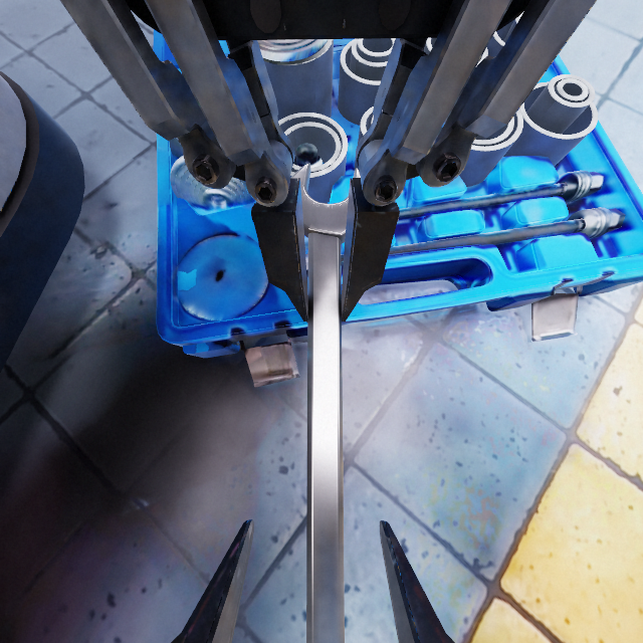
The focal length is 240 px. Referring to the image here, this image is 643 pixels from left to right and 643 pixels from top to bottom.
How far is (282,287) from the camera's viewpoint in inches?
3.43

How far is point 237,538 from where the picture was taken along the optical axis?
0.074 m

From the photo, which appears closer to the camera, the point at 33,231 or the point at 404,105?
the point at 404,105

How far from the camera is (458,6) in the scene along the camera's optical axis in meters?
0.033

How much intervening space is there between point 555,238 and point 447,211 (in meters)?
0.102

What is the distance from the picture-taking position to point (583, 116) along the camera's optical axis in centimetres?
25.5

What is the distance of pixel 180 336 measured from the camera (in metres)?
0.207

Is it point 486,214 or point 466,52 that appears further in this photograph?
point 486,214

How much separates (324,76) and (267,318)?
263mm

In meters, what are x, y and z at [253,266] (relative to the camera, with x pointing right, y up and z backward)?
(-0.066, 0.053, -0.231)

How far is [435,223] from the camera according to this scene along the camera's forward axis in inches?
9.36

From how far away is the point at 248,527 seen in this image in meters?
0.078

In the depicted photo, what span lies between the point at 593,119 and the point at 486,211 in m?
0.129

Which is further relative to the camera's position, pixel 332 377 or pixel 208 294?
pixel 208 294

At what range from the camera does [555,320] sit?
252mm

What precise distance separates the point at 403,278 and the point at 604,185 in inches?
9.22

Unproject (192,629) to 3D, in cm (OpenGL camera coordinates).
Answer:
(-2.9, -6.9, -5.4)
